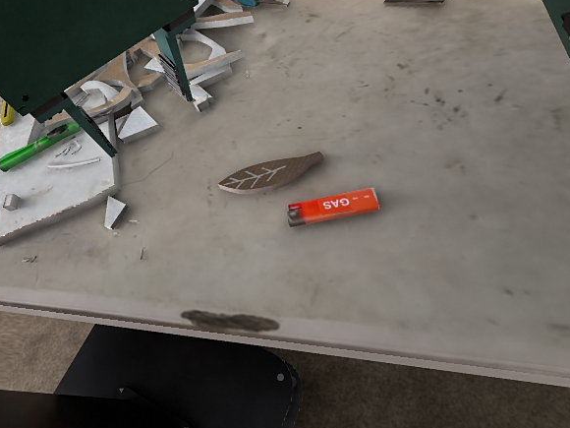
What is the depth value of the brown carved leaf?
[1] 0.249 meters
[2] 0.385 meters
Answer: [2]
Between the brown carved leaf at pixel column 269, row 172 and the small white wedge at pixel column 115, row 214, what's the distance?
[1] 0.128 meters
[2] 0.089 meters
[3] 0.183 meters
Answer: [3]
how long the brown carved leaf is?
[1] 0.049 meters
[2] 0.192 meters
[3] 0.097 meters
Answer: [3]
